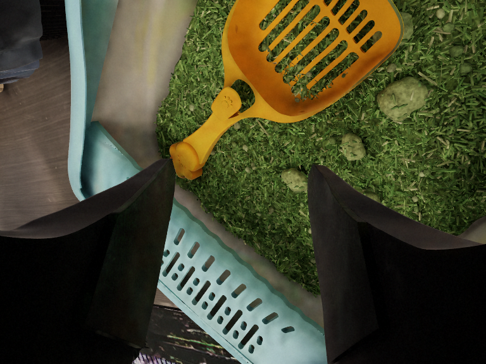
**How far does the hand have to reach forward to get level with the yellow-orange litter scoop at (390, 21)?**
12.0 cm

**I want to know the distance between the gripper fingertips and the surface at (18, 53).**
28.9 cm

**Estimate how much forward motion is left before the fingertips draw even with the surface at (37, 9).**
19.0 cm

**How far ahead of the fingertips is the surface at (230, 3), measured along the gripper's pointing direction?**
19.3 cm

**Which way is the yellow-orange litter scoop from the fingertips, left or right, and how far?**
8.8 cm right

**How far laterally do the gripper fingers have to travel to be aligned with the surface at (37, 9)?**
17.4 cm left

